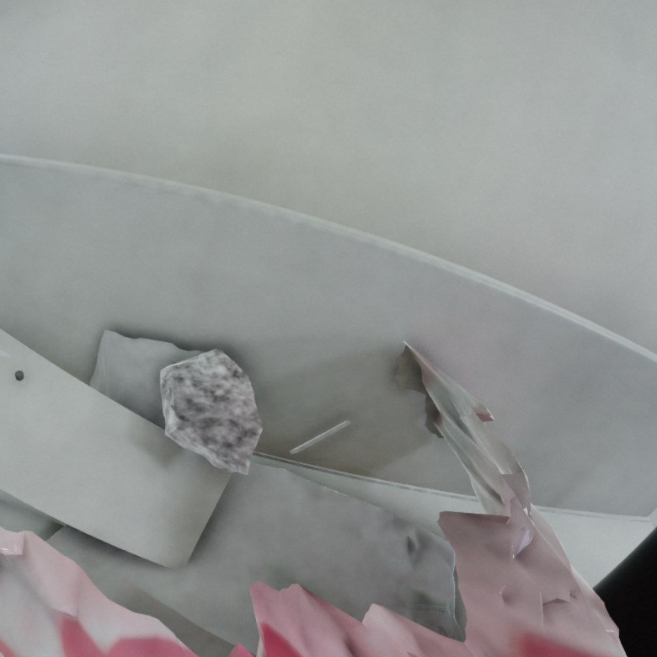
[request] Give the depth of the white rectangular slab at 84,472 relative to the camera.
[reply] The range from the camera to the white rectangular slab at 84,472 is 16.2 cm.
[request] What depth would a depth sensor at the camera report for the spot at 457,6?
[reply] From where the picture was taken, the spot at 457,6 is about 14.7 cm away.
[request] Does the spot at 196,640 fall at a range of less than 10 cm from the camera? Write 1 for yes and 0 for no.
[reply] 0
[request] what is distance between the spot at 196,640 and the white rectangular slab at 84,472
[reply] The segment joining the spot at 196,640 and the white rectangular slab at 84,472 has a length of 9.2 cm.
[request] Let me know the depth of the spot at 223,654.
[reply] Relative to the camera, the spot at 223,654 sits at a depth of 12.4 cm.
